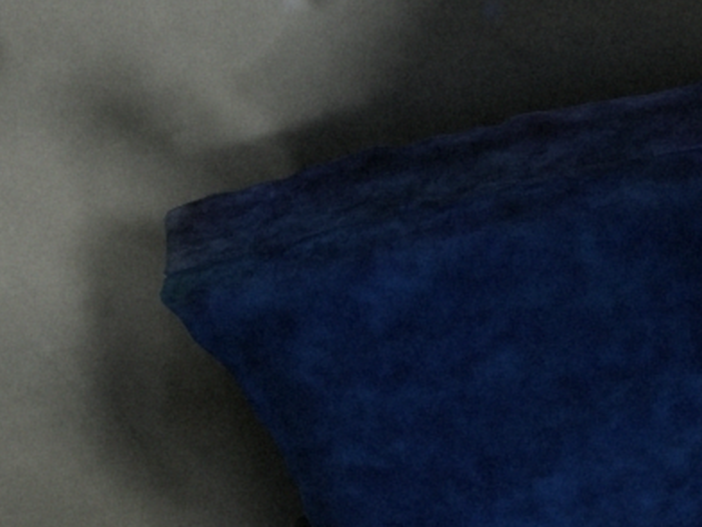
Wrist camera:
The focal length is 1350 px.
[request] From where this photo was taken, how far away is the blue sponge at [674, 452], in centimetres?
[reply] It's roughly 14.0 cm from the lens.
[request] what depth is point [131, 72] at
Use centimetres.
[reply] Somewhere near 15.1 cm.
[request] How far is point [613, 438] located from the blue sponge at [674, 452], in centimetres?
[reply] Somewhere around 0.7 cm.
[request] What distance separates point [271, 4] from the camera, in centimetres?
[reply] Around 14.8 cm.
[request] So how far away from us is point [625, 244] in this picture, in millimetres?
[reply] Point [625, 244] sits about 128 mm away.
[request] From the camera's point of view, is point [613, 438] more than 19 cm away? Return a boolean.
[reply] false
